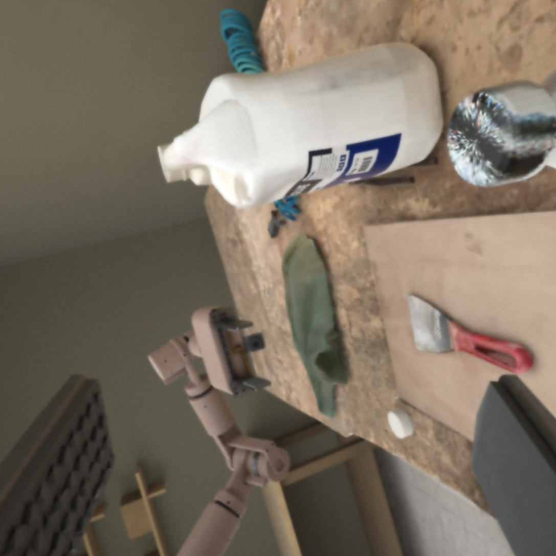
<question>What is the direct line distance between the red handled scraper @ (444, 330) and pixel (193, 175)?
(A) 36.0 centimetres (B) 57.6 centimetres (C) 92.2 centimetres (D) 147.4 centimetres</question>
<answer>(A) 36.0 centimetres</answer>
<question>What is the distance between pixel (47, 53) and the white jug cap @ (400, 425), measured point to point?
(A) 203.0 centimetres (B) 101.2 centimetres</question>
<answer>(B) 101.2 centimetres</answer>
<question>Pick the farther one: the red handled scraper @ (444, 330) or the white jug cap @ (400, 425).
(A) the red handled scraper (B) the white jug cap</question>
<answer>(B) the white jug cap</answer>
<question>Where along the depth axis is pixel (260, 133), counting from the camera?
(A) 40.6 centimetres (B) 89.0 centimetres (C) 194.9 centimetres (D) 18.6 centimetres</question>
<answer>(A) 40.6 centimetres</answer>
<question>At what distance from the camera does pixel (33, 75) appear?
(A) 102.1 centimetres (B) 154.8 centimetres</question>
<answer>(A) 102.1 centimetres</answer>
